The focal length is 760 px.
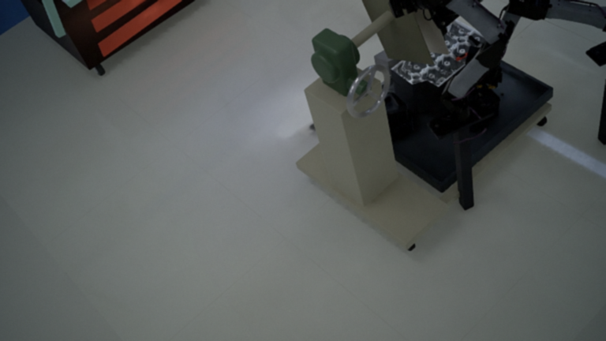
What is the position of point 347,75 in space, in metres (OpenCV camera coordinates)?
(0.145, -0.309, 2.455)

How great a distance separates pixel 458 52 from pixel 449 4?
3.350 ft

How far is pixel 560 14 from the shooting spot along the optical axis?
8.384 feet

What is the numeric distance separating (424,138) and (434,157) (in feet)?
0.36

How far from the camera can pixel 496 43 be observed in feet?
7.11

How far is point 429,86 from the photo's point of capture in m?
3.04

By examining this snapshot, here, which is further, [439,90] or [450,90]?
[439,90]

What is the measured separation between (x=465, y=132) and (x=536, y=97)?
664 mm

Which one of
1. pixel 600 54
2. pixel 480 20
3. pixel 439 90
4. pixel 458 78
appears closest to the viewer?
pixel 480 20

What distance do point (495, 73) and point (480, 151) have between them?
1.009 feet

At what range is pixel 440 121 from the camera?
256.0 cm

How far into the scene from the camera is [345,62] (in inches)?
95.03

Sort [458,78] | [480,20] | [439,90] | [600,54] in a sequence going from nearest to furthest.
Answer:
[480,20], [458,78], [600,54], [439,90]

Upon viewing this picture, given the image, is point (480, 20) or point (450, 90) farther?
point (450, 90)

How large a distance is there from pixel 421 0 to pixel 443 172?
936mm

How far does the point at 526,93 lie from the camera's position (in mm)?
3121

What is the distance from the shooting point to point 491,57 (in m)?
2.22

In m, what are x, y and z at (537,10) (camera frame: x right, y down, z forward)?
(0.792, -0.539, 2.548)

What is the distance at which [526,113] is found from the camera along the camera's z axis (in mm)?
3011

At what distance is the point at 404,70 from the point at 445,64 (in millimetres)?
167

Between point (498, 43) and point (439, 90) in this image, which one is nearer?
point (498, 43)

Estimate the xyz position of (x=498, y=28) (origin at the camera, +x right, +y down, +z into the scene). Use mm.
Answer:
(560, -406, 2166)

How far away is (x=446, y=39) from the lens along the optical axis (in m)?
3.21
